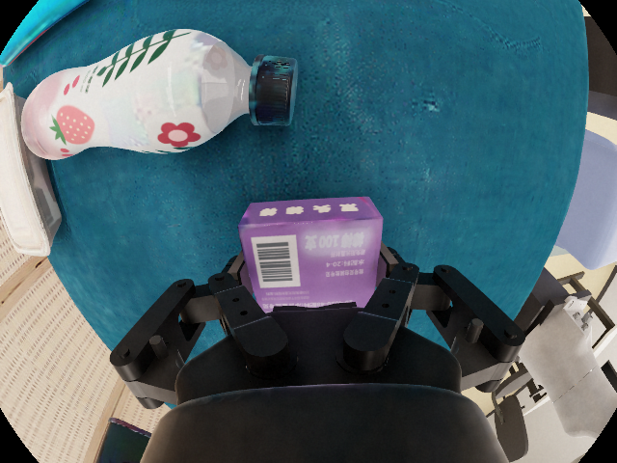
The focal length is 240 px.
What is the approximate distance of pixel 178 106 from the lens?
86 millimetres

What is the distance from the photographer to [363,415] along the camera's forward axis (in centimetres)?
2.2

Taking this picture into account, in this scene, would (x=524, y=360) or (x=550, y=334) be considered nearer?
(x=550, y=334)

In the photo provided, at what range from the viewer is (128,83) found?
7.3 centimetres

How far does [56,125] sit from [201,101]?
10.7cm

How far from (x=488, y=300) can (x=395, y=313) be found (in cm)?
4.2

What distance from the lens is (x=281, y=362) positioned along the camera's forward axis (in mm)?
56

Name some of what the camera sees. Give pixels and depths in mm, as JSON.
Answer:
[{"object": "food box", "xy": [49, 220], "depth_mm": 154}, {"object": "strawberry drink bottle", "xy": [156, 106], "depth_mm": 81}]

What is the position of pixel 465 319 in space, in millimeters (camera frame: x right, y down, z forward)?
(58, 33, 74)

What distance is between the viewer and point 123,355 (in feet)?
0.180

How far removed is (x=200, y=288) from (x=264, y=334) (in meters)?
0.062

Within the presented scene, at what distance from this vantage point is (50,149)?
0.092 meters

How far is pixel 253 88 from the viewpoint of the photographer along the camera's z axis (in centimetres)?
9.3

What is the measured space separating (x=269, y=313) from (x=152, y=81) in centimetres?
10.6

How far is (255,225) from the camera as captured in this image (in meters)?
0.117

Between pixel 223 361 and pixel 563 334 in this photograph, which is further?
pixel 563 334

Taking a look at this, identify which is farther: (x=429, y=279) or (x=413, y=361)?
(x=429, y=279)

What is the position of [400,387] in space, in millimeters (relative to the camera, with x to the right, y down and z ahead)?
(12, 21, 27)
